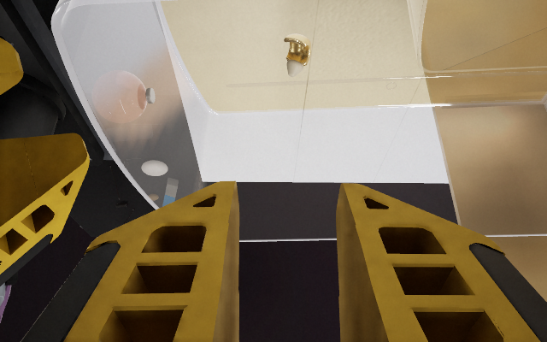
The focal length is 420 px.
What lateral correction lines the TCP up with the gold earring seen at (295, 61), in millimeters? Leave out the unit. Positive means right.
5

For point (26, 53), what's the left/right correction for the gripper, in millimeters? Leave out the unit. Use signs: + is right.
-168

Tell me the sideways offset of point (23, 43) relative to the end effector. I need it in millimeters. Leave out the unit. Use signs: + is right.
-165

Looking at the gripper, is point (527, 275) off to its left or its right?
right

Moving forward 110 mm along where it's aimed, does the hand stay short of the gold earring seen at (295, 61)? Reply YES or NO.
NO.

